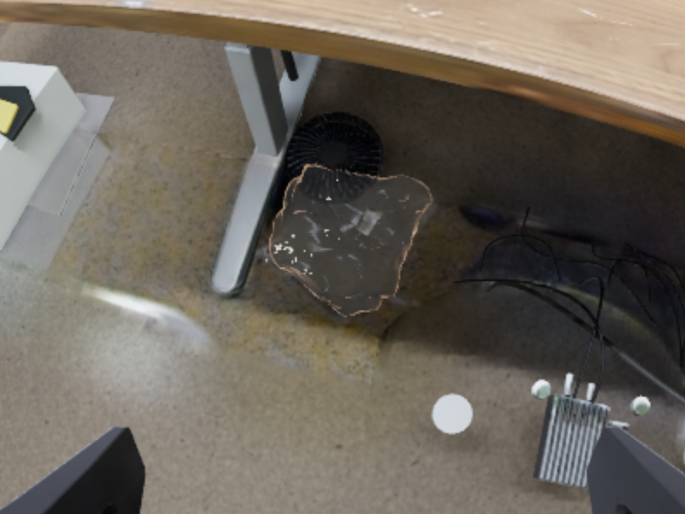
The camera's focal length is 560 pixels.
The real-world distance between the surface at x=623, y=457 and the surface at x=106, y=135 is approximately 1.430 m.
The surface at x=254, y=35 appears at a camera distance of 0.314 m.
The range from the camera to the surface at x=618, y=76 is 0.279 m.
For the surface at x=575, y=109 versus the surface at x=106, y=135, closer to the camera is the surface at x=575, y=109.
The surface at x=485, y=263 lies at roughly 1.157 m from the camera.
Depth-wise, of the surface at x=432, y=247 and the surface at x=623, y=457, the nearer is the surface at x=623, y=457.
